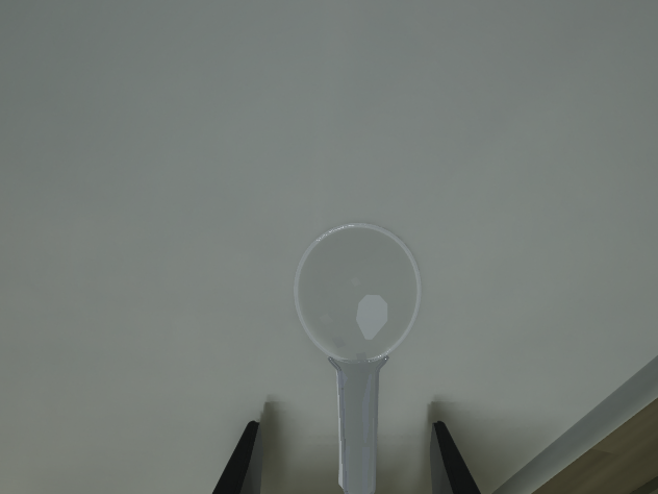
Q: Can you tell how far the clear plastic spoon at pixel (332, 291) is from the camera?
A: ~10.3 centimetres
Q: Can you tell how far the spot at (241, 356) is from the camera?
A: ~11.9 centimetres
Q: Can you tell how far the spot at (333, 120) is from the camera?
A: ~8.1 centimetres
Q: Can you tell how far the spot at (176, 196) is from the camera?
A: ~9.1 centimetres
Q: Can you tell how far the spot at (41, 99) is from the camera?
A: ~8.1 centimetres
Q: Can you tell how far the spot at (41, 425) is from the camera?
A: ~13.9 centimetres
